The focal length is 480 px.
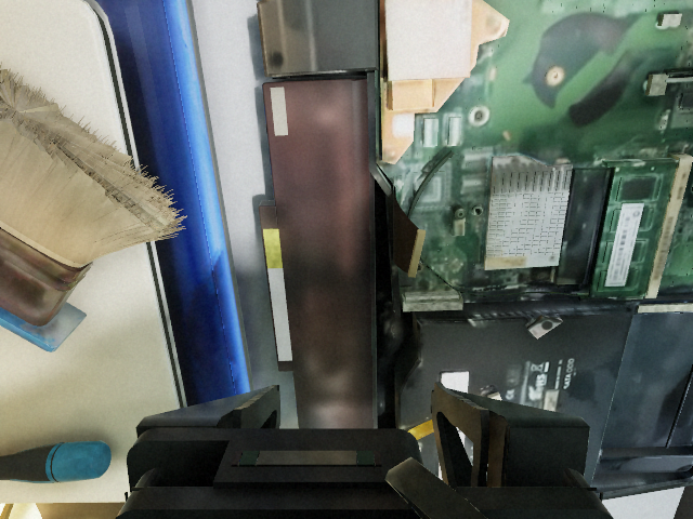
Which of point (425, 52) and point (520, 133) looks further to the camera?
point (520, 133)

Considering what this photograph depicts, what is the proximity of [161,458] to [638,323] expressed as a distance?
0.25m

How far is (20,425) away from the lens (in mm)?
235

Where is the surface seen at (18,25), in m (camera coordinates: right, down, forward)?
(-0.109, -0.078, 0.159)

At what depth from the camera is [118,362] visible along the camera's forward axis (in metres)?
0.22

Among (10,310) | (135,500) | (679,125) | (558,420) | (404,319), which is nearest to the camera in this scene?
(135,500)

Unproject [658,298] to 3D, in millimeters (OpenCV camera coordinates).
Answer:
(161, 20, 245)

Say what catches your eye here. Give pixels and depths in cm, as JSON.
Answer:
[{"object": "blue black screwdriver", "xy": [28, 464], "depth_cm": 22.7}, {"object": "blue handled brush", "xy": [52, 188], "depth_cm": 15.7}, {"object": "dark long bar", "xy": [331, 185], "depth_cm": 20.9}]

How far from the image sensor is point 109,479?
251mm

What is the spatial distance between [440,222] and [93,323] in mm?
164

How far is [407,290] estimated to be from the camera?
245 millimetres

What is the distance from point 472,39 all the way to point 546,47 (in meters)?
0.03

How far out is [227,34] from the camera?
209 mm

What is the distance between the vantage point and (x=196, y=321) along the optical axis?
0.23 metres

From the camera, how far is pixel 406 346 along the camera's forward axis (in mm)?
265

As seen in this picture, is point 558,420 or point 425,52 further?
point 425,52

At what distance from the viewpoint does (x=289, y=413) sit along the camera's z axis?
303mm

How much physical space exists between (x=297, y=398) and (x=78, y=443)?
10.8 centimetres
